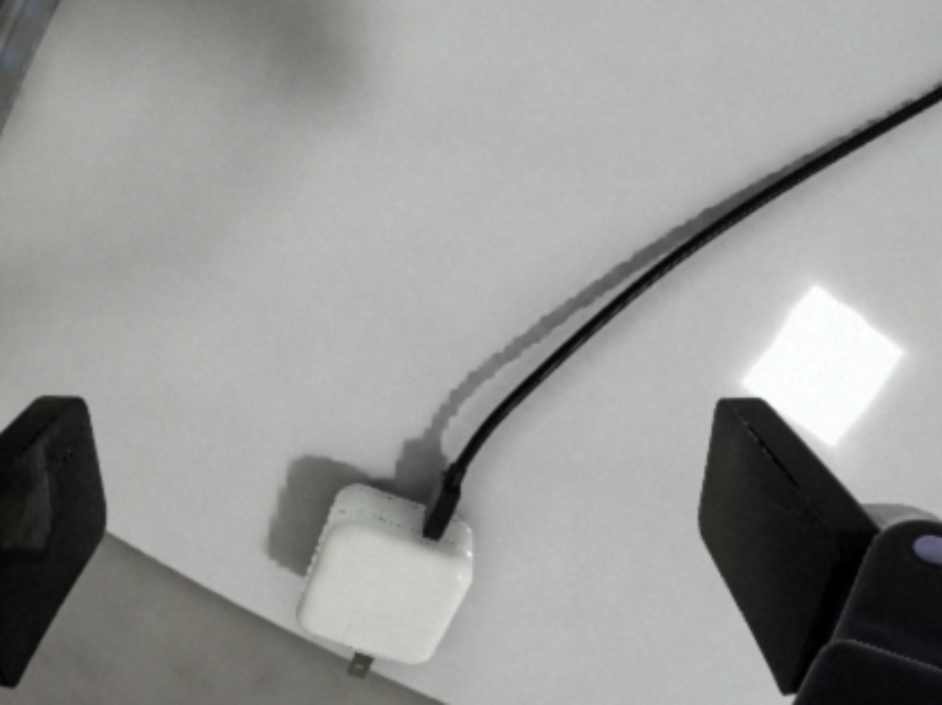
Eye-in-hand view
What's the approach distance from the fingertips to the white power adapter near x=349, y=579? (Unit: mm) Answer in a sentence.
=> Only counting the approach direction, the white power adapter near x=349, y=579 is forward of the fingertip plane by 79 mm.
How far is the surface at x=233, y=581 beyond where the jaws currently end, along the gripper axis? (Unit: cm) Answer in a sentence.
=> Measured along the approach axis, the fingertips are short of the surface at x=233, y=581 by 11 cm.
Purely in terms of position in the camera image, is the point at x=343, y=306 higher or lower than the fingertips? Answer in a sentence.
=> The point at x=343, y=306 is higher in the camera image.
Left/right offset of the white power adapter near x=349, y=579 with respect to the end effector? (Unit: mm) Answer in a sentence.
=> With respect to the gripper tips, the lateral displacement of the white power adapter near x=349, y=579 is 17 mm left.
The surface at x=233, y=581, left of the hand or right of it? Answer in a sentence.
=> To line up with the surface at x=233, y=581, the gripper must shift left.
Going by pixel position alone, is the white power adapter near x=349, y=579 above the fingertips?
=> No.
